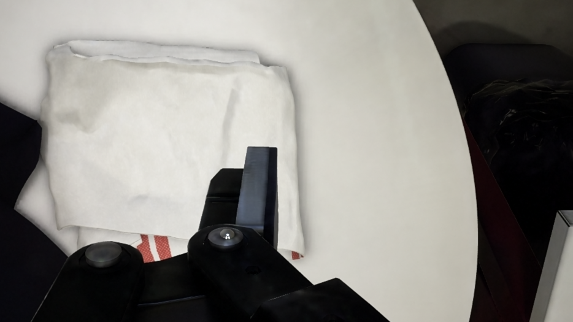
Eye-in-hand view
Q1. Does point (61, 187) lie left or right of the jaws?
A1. Left

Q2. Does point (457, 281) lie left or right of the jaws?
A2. Right

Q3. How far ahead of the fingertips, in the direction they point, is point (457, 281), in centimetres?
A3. 33.7 centimetres

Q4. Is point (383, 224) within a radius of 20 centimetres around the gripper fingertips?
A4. No

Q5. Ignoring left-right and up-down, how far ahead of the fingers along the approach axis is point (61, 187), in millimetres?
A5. 312 millimetres

